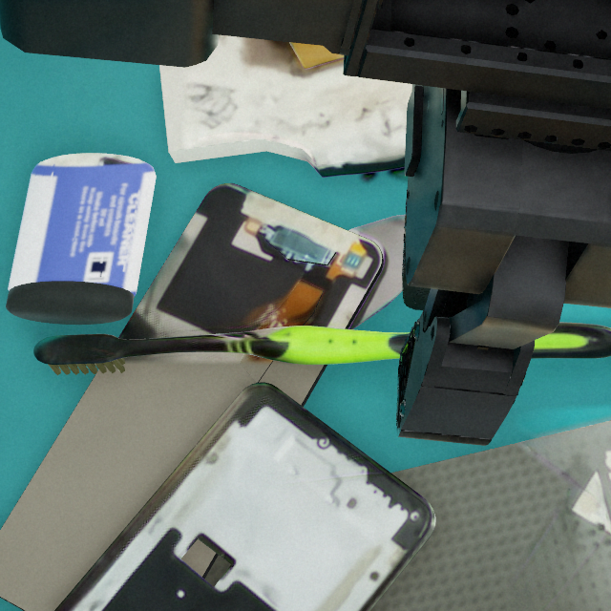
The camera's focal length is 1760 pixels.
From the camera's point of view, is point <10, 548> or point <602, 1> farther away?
Point <10, 548>.

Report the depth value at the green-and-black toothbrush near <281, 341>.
560 mm.

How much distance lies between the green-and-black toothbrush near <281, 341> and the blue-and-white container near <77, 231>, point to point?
81 mm.

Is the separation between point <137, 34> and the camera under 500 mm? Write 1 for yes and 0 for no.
1

